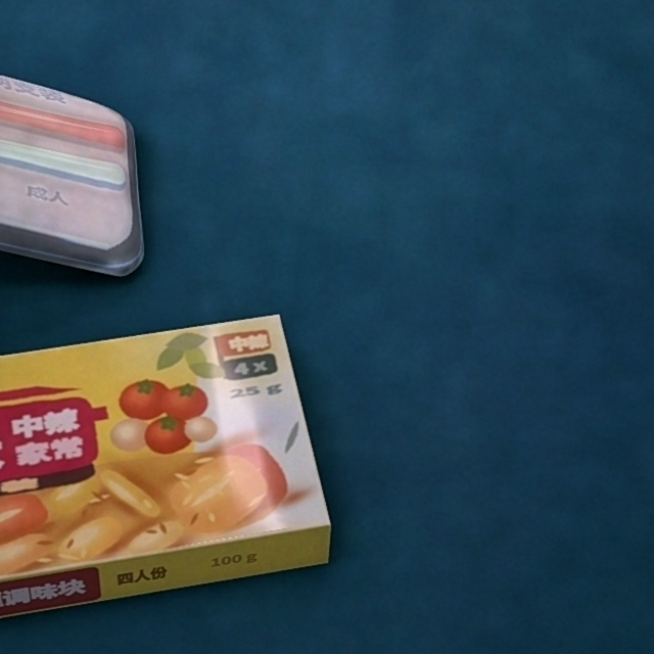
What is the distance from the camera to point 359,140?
70.0 cm

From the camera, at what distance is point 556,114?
710mm

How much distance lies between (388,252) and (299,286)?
1.24 inches

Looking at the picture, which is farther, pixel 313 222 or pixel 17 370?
pixel 313 222

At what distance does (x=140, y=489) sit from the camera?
592 millimetres

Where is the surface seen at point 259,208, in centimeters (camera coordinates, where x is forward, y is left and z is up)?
(68.2, 2.2, 3.8)

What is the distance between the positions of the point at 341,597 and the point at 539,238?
0.146 meters

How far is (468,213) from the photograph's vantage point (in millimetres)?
684

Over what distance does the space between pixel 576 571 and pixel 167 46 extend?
0.237m

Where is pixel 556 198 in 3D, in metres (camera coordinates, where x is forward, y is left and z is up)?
(0.689, -0.075, 0.042)

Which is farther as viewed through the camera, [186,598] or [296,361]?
[296,361]

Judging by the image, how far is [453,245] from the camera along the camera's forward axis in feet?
2.219

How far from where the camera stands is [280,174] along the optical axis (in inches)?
27.19

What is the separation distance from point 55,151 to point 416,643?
0.624 ft

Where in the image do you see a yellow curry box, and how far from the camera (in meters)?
[111,454], 0.598 meters

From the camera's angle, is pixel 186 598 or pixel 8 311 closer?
pixel 186 598

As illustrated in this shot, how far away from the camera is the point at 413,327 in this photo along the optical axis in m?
0.657

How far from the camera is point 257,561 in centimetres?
59.6
